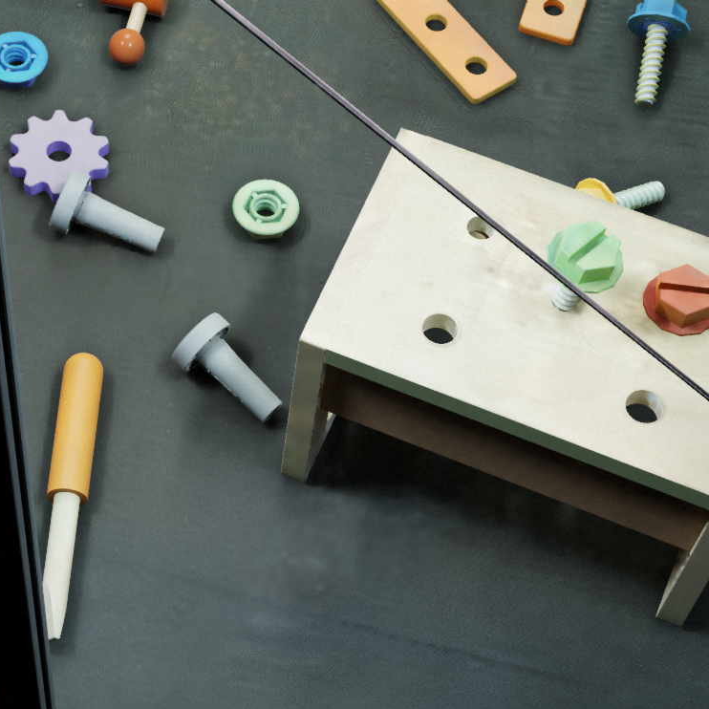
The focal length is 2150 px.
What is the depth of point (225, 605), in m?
1.012
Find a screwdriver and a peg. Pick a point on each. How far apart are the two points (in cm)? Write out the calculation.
Screwdriver: at (78, 455), depth ~ 102.8 cm
Peg: at (75, 186), depth ~ 109.0 cm
Offset across the image ~ 13.4 cm
Depth offset = 109.0 - 102.8 = 6.2 cm
Total distance = sqrt(offset across the image**2 + depth offset**2) = sqrt(13.4**2 + 6.2**2) = 14.8 cm
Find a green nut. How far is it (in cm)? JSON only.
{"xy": [248, 204], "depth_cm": 111.9}
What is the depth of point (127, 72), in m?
1.170
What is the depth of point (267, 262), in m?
1.110
